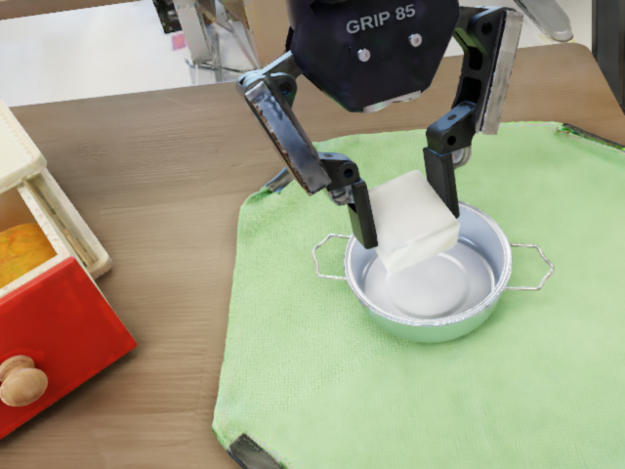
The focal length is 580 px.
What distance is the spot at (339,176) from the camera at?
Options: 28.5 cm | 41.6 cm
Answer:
28.5 cm
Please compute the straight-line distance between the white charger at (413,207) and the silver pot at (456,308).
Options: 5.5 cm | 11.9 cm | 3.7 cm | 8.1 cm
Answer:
8.1 cm
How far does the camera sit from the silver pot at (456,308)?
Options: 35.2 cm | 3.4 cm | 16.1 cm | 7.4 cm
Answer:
35.2 cm
